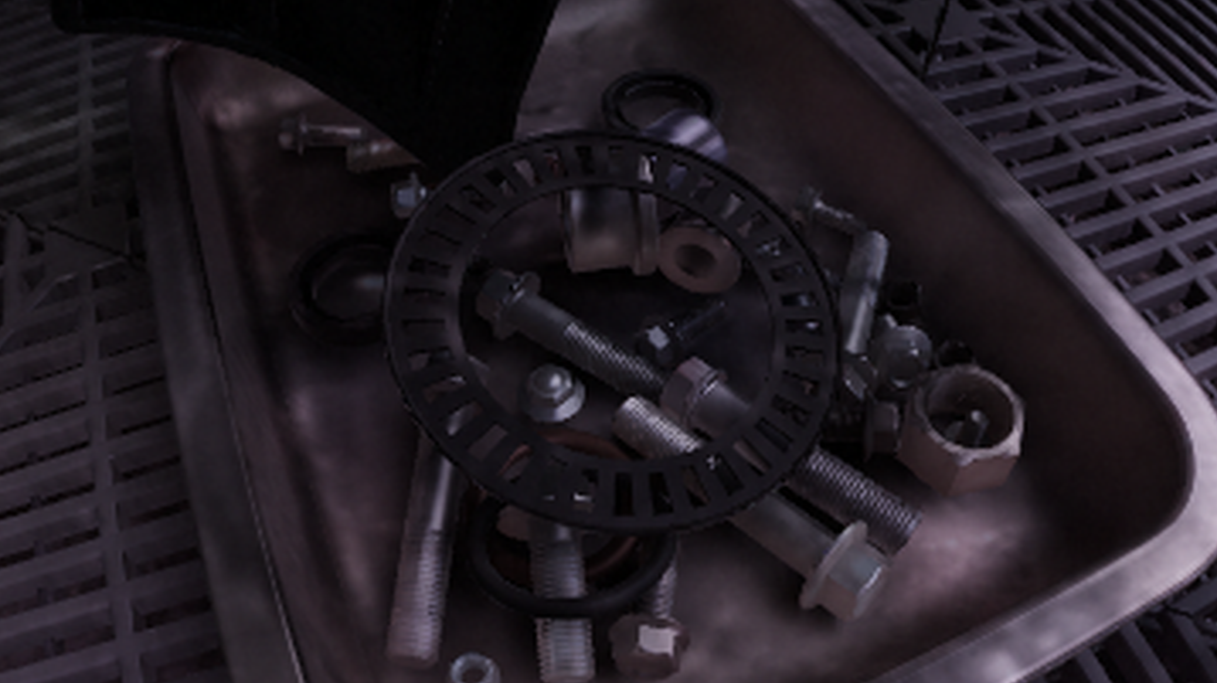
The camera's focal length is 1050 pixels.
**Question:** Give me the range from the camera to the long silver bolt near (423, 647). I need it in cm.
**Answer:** approximately 18.3 cm

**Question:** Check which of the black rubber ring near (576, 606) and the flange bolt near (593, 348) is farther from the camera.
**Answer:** the flange bolt

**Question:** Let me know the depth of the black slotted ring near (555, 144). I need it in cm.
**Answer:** approximately 22.8 cm

